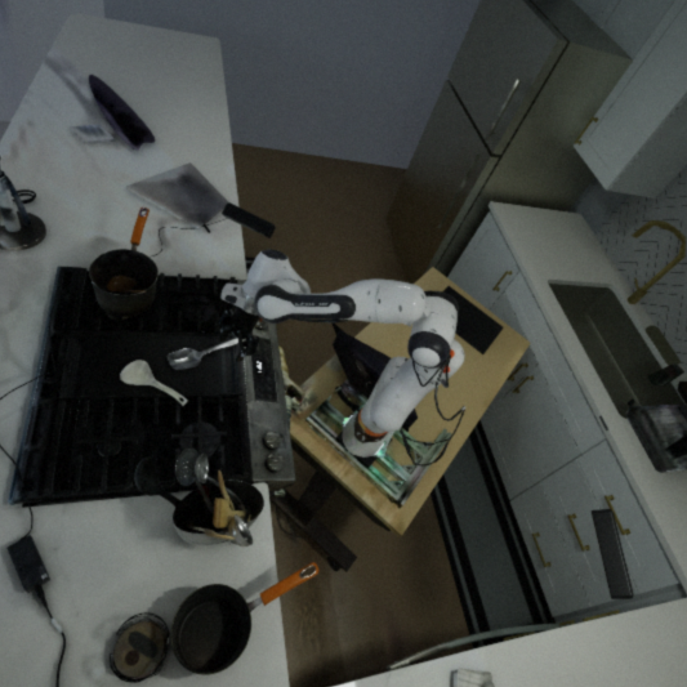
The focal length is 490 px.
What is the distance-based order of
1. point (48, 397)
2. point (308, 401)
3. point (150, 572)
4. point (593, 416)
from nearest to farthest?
1. point (150, 572)
2. point (48, 397)
3. point (308, 401)
4. point (593, 416)

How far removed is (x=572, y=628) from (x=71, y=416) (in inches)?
60.37

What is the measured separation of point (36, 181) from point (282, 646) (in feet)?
5.84

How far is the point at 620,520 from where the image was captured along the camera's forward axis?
187.0cm

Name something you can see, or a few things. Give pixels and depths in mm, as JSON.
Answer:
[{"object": "dark grey pan", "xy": [219, 639], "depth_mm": 1172}, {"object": "stove grate", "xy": [63, 405], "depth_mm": 1354}, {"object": "metal serving utensil", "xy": [187, 353], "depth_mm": 1554}, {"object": "dark pot", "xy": [102, 271], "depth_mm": 1561}]

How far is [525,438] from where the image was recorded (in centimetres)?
239.5

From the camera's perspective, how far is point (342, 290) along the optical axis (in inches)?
47.02

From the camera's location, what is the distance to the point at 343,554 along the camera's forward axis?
2.14 m

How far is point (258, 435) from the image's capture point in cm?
148.9

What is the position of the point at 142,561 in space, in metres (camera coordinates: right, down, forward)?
(-0.487, 0.529, 1.226)

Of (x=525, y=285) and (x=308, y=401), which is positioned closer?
(x=308, y=401)

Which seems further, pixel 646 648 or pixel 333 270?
pixel 333 270

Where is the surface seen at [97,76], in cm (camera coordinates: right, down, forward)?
(-116.4, -126.5, 232.4)

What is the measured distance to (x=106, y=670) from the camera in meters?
1.09

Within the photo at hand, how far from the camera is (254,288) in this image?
1.31 m

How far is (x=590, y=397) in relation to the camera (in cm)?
198.4

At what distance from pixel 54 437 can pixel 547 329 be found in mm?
1966

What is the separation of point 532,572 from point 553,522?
0.41 m
